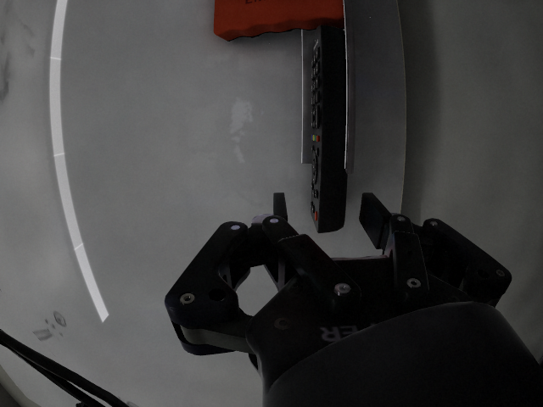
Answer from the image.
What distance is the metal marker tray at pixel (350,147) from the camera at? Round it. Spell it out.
Seventeen centimetres.
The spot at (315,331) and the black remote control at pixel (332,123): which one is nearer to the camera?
The spot at (315,331).
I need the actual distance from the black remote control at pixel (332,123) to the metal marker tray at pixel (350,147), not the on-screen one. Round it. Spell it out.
Two centimetres.
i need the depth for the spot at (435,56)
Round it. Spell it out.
Twenty-two centimetres.
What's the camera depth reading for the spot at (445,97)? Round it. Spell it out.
Twenty-three centimetres.
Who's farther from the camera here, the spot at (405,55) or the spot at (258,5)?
The spot at (405,55).
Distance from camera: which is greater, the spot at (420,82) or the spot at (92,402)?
The spot at (420,82).
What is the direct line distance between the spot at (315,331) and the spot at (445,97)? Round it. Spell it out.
Twenty-nine centimetres.
